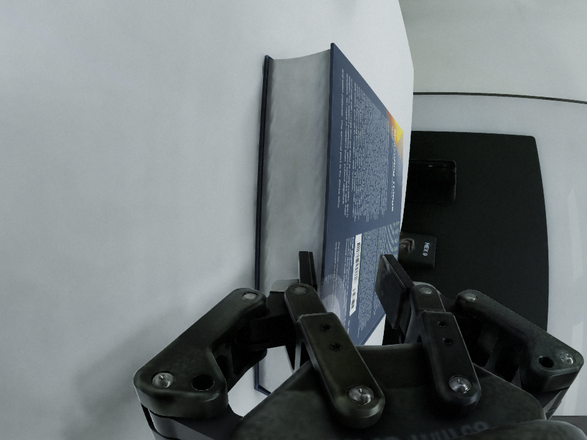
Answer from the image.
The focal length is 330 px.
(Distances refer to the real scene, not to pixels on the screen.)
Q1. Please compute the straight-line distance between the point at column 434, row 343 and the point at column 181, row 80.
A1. Just about 13.5 cm.

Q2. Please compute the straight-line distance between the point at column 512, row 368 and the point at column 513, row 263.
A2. Just about 91.3 cm.

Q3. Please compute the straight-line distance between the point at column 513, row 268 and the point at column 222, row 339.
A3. Just about 98.0 cm.

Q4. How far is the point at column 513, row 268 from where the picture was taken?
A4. That's 80.4 cm.

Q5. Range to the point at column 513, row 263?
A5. It's roughly 81.1 cm from the lens.

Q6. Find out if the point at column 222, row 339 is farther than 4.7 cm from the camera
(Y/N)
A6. Y

